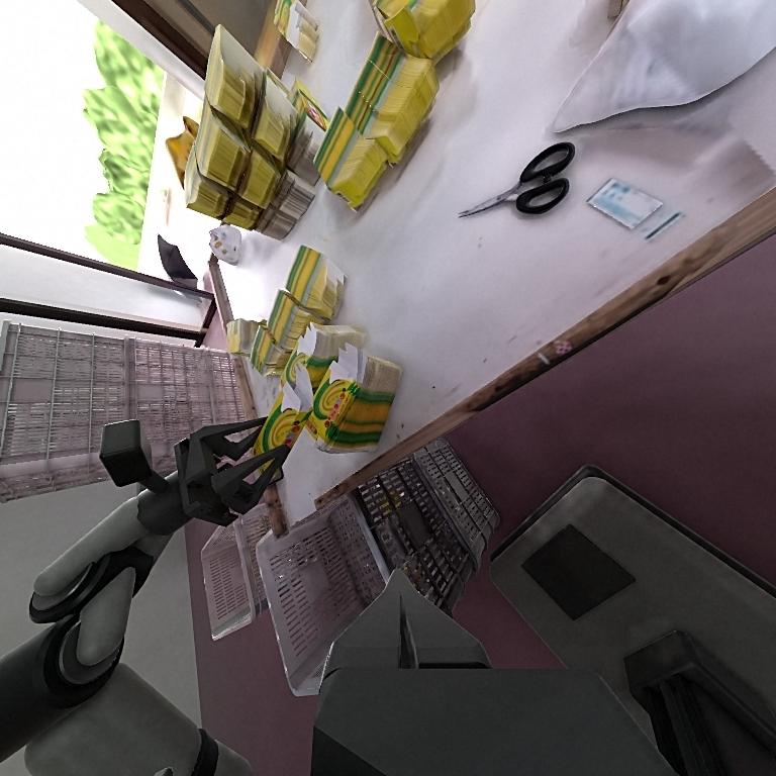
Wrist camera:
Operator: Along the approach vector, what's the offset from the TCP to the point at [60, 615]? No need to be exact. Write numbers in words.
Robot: six centimetres
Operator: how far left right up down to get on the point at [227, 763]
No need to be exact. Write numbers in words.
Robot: left by sixteen centimetres; down by twenty-six centimetres
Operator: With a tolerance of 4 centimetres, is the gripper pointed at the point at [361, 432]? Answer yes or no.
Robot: no
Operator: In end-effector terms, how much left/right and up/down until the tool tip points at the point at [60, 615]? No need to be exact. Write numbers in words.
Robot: left by twenty-seven centimetres; down by seven centimetres
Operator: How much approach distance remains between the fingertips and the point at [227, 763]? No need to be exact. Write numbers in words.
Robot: eleven centimetres
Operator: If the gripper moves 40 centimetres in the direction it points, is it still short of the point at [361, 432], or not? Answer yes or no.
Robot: no
